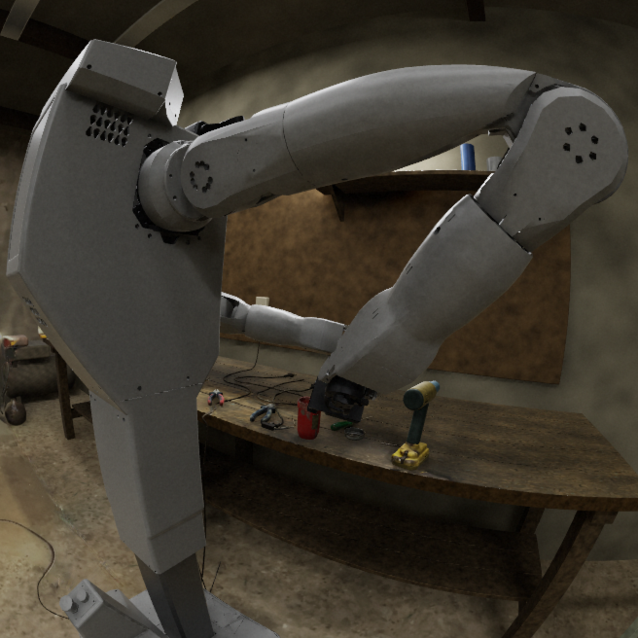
Tell me if the spot at (384, 630) is farther away than the spot at (586, 504). Return a boolean. true
what's the gap in depth from the spot at (532, 146) to the spot at (119, 592) 371 millimetres
closest to cam between the spot at (183, 630) and the spot at (286, 605)? the spot at (183, 630)
Would you say the spot at (529, 508) sits under 2000 millimetres away from the camera? Return a boolean. true
